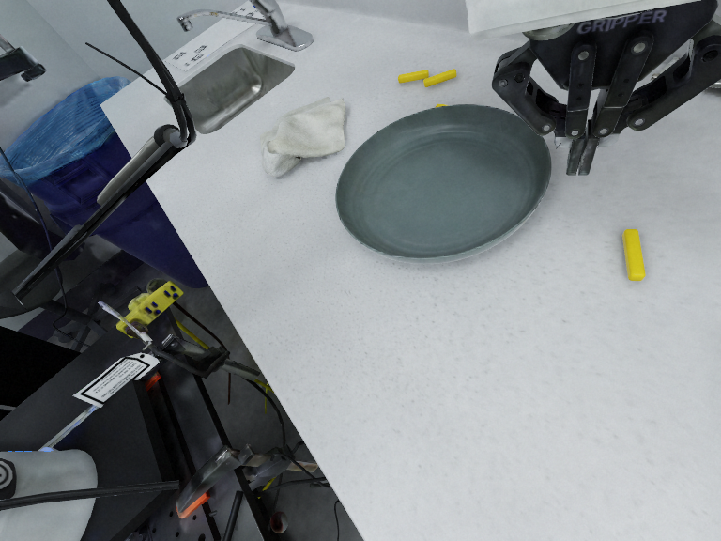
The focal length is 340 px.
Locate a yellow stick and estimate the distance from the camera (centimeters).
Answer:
(632,257), 30.4 centimeters

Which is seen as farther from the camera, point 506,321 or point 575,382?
point 506,321

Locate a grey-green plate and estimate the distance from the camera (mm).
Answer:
[428,162], 460 mm

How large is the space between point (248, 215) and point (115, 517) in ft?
1.339

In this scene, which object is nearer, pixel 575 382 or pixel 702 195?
pixel 575 382

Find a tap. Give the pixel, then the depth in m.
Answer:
(276,20), 0.818 m

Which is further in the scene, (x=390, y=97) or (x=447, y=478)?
(x=390, y=97)

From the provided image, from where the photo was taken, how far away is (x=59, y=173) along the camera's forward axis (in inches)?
43.14

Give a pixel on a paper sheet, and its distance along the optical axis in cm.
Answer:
(217,38), 103.3 cm

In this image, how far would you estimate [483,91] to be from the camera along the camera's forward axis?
50.9 cm

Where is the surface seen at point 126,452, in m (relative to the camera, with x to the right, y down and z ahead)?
(-0.295, 0.229, 0.425)

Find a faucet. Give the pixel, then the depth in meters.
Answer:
[297,35], 0.812 meters

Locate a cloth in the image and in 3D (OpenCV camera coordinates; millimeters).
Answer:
(321, 137), at (-64, -217, 550)

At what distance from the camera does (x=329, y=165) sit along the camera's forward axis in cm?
53.2

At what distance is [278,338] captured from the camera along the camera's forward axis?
15.43 inches

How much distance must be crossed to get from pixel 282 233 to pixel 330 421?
10.56 inches

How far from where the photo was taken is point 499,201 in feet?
1.281

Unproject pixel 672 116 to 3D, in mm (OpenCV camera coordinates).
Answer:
(353, -174, 382)

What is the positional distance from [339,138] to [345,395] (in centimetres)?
39.9

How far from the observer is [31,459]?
390 mm

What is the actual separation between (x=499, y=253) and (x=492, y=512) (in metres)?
0.232

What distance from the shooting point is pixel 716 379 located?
25.1 centimetres

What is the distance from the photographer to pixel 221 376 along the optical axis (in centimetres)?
142.7
